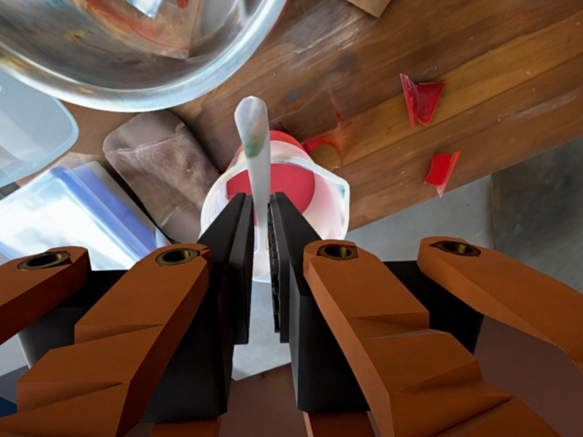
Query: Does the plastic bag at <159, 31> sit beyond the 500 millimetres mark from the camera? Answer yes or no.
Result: no
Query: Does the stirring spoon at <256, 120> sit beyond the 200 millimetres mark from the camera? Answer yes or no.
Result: no
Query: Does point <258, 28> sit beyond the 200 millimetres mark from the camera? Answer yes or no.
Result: no
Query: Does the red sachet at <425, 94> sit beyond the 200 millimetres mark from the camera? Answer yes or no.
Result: yes
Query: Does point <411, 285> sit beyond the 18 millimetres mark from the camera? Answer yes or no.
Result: yes
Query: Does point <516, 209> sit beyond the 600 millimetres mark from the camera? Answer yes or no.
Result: yes
